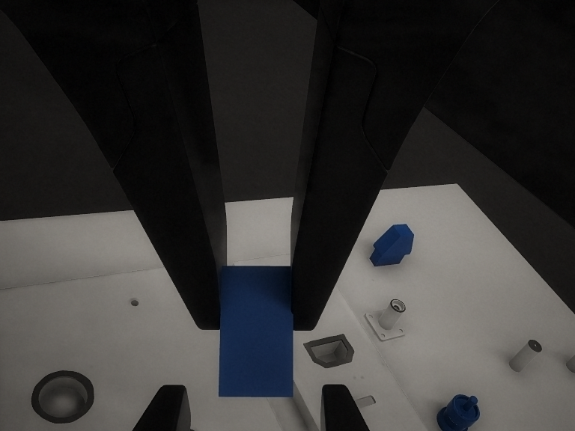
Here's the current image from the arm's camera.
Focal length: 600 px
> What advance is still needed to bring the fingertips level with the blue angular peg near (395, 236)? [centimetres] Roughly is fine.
About 19 cm.
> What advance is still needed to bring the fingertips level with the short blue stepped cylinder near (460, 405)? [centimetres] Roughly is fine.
About 10 cm.
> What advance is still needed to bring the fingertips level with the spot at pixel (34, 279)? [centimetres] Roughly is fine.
About 13 cm.
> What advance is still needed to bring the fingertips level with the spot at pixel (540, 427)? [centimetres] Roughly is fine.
About 10 cm.
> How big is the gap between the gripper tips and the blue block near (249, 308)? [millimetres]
About 18 mm.
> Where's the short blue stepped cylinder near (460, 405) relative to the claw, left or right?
Right.
